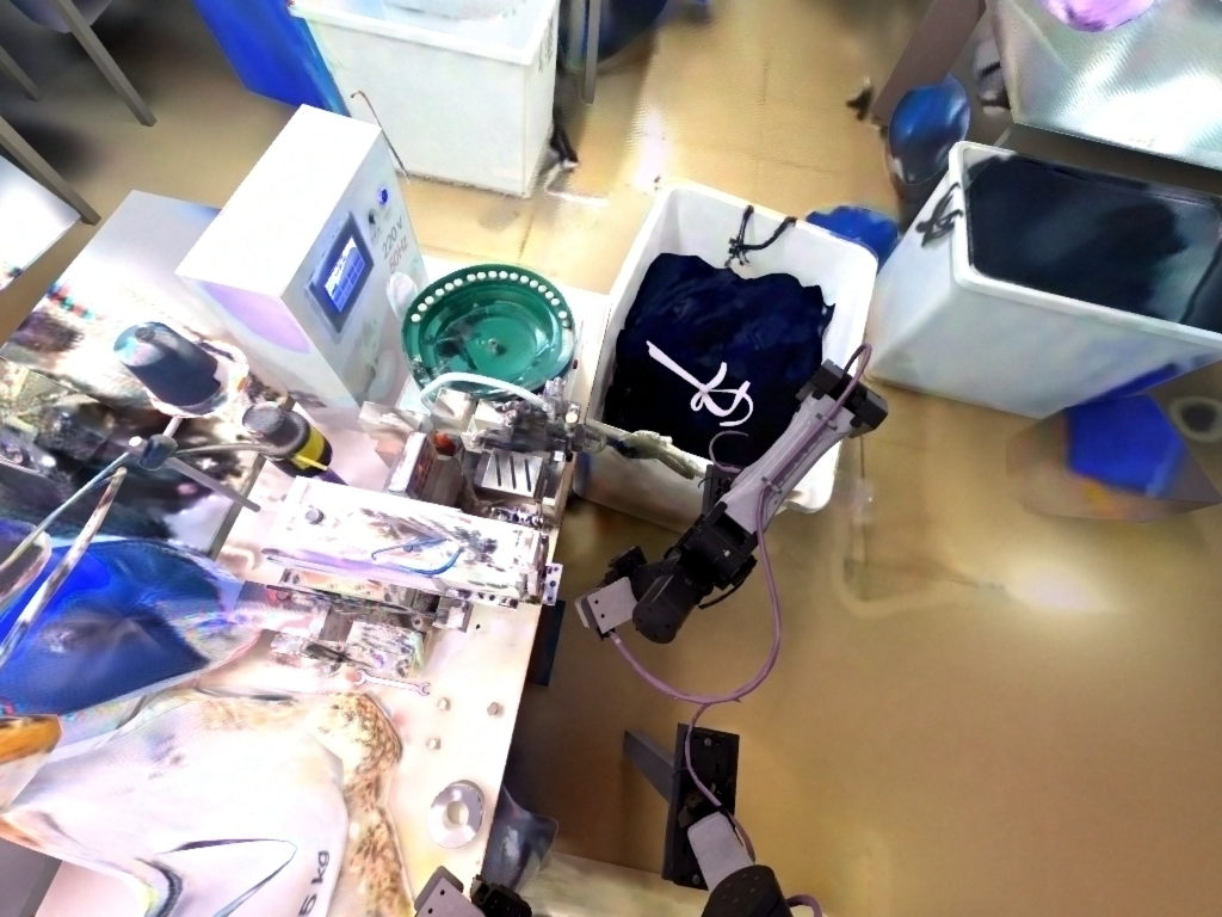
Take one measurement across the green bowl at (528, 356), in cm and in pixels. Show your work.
True size ≈ 29.1 cm
Edges: (402, 325), (576, 331)
Size in pixels = √((576 - 402)² + (331 - 325)²) = 174 px
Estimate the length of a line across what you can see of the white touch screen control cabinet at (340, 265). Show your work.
True size ≈ 36.8 cm
Edges: (263, 366), (400, 187)
Size in pixels = √((400 - 263)² + (366 - 187)²) = 225 px
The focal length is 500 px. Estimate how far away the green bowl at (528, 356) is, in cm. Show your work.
Depth = focal length · true size / size in pixels = 500 · 29.1 / 174 = 83.6 cm
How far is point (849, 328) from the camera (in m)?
1.42
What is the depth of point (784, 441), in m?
0.58
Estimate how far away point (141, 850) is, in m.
0.52
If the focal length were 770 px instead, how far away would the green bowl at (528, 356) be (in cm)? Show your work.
Depth = focal length · true size / size in pixels = 770 · 29.1 / 174 = 128.8 cm
